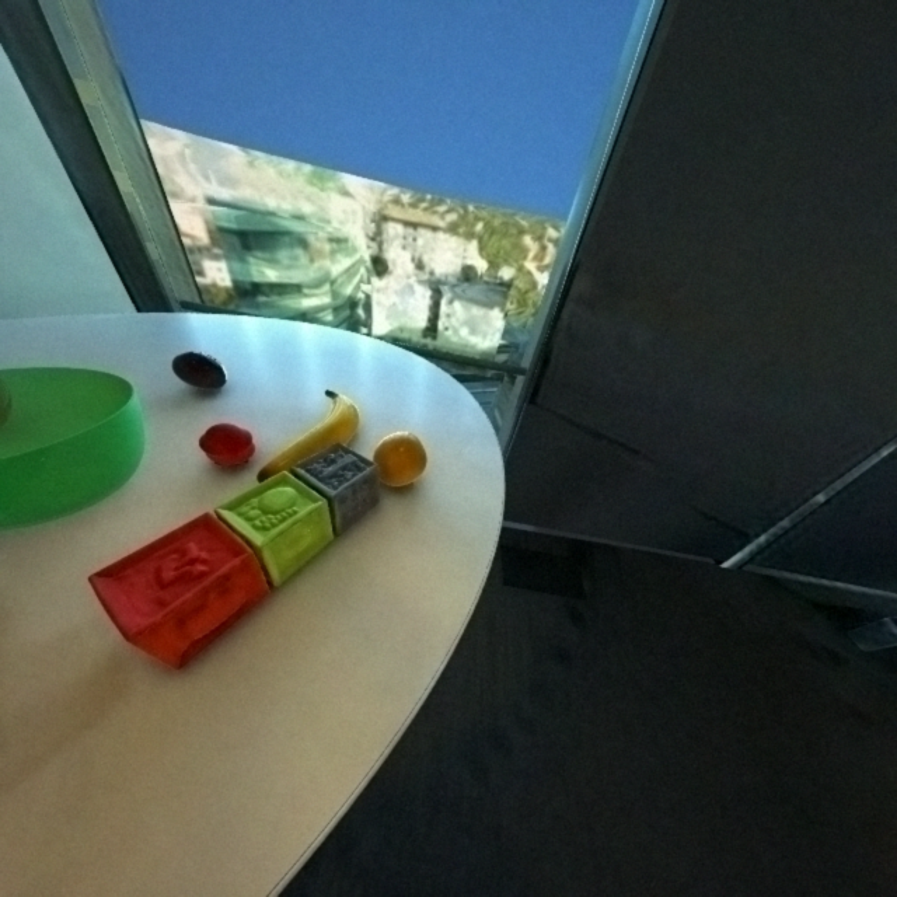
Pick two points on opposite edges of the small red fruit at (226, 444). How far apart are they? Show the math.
Physical size ~ 4.4 cm
Edge pixels: (219, 465), (234, 424)
Size in pixels = sqrt((234 - 219)**2 + (465 - 424)**2) = 44 px
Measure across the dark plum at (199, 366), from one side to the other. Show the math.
Physical size ~ 4.9 cm
Edge pixels: (199, 352), (199, 388)
Size in pixels = 388 - 352 = 36 px
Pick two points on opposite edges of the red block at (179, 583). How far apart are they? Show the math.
Physical size ~ 7.4 cm
Edge pixels: (152, 542), (217, 639)
Size in pixels = sqrt((217 - 152)**2 + (639 - 542)**2) = 117 px
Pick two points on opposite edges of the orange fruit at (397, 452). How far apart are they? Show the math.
Physical size ~ 5.6 cm
Edge pixels: (390, 434), (409, 483)
Size in pixels = sqrt((409 - 390)**2 + (483 - 434)**2) = 53 px
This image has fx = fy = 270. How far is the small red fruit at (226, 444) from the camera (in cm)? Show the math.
Distance from the camera = focal length * physical size / size in pixels = 270 * 4.4 / 44 = 27.0 cm
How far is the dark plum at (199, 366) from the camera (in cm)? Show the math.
Distance from the camera = focal length * physical size / size in pixels = 270 * 4.9 / 36 = 36.8 cm
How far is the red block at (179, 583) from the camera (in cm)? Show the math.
Distance from the camera = focal length * physical size / size in pixels = 270 * 7.4 / 117 = 17.1 cm
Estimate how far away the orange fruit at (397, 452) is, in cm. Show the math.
Distance from the camera = focal length * physical size / size in pixels = 270 * 5.6 / 53 = 28.5 cm
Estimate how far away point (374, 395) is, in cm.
46.8
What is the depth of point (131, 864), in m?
0.116
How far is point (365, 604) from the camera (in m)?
0.209
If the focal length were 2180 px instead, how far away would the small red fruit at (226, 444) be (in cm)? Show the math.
Distance from the camera = focal length * physical size / size in pixels = 2180 * 4.4 / 44 = 218.0 cm
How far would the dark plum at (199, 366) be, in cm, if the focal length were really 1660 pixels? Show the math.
Distance from the camera = focal length * physical size / size in pixels = 1660 * 4.9 / 36 = 225.9 cm
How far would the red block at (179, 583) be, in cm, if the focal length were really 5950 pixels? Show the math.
Distance from the camera = focal length * physical size / size in pixels = 5950 * 7.4 / 117 = 376.3 cm
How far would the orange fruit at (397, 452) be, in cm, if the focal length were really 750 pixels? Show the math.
Distance from the camera = focal length * physical size / size in pixels = 750 * 5.6 / 53 = 79.2 cm
